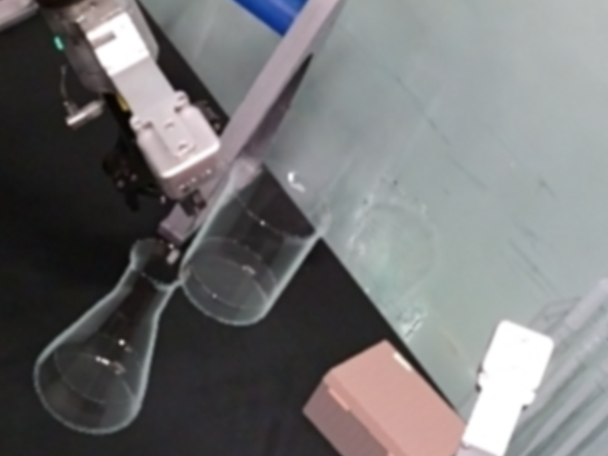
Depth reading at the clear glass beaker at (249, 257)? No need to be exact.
42 inches or so.
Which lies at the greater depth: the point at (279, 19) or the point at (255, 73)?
The point at (255, 73), it's more distant.
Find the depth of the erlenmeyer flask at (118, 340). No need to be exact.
It's roughly 36 inches from the lens.
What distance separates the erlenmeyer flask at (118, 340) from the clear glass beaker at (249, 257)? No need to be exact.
Around 7 inches, point to point.
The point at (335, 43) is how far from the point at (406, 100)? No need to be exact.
That's roughly 4 inches.
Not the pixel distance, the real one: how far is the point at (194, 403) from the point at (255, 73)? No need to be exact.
About 16 inches, straight-line.
